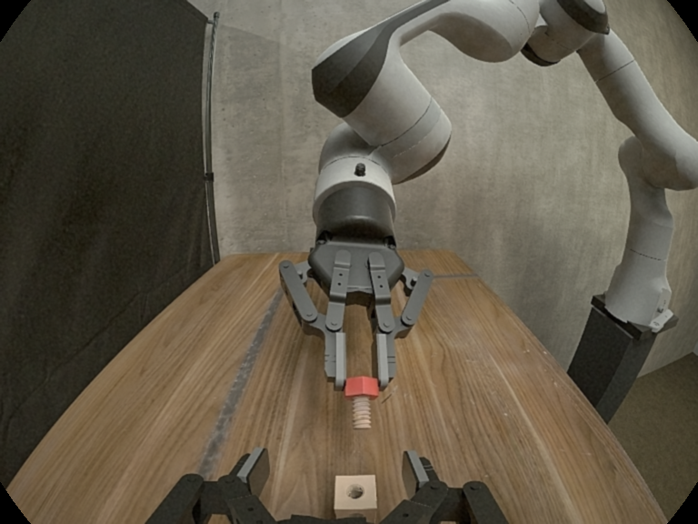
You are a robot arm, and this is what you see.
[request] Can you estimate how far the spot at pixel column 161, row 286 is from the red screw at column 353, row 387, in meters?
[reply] 0.599
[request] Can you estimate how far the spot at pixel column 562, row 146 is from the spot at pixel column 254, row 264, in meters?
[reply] 1.098
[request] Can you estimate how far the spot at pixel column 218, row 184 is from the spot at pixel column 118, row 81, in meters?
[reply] 0.516
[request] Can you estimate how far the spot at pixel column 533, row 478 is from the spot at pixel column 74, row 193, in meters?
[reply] 0.719
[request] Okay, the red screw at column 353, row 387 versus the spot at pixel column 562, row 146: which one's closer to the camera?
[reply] red screw at column 353, row 387
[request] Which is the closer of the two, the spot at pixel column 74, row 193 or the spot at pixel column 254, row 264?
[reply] spot at pixel column 74, row 193
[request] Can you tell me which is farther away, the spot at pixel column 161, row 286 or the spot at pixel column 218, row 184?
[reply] spot at pixel column 218, row 184
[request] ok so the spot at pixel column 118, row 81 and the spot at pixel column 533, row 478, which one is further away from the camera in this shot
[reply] spot at pixel column 118, row 81
